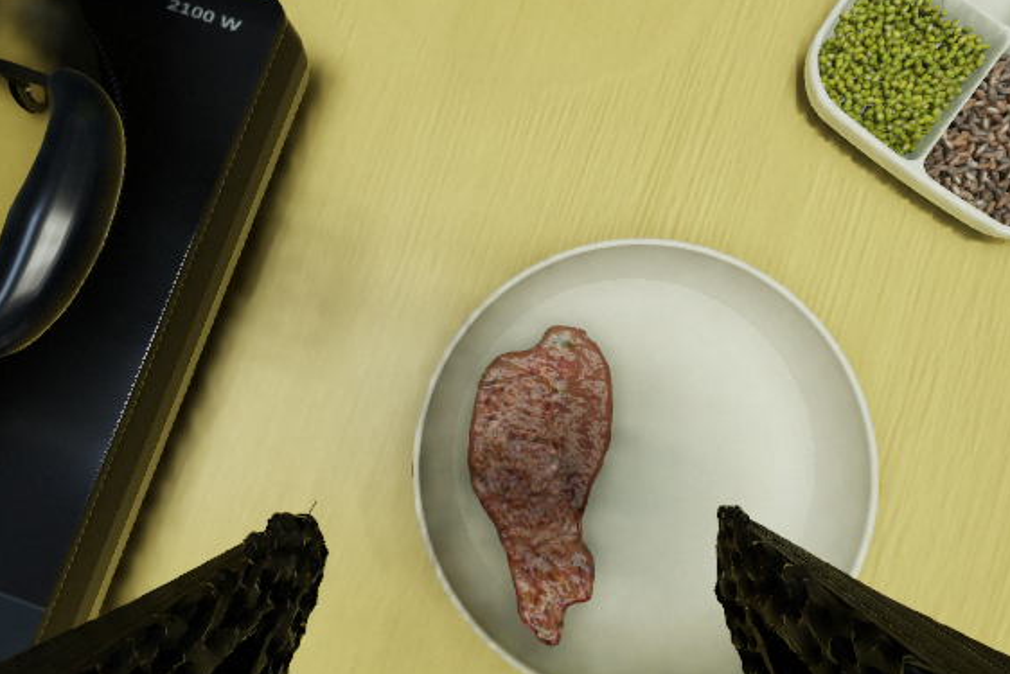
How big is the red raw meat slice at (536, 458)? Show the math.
Real size ≈ 13.7 cm
Edge pixels: (519, 614), (552, 325)
Size in pixels = √((552 − 519)² + (614 − 325)²) = 291 px
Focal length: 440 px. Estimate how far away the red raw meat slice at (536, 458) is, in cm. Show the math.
Depth = focal length × real size ÷ size in pixels = 440 × 13.7 ÷ 291 = 20.7 cm
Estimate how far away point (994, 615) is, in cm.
22.4
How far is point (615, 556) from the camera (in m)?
0.22
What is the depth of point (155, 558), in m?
0.23
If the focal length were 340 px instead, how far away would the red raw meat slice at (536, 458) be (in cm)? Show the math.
Depth = focal length × real size ÷ size in pixels = 340 × 13.7 ÷ 291 = 16.0 cm
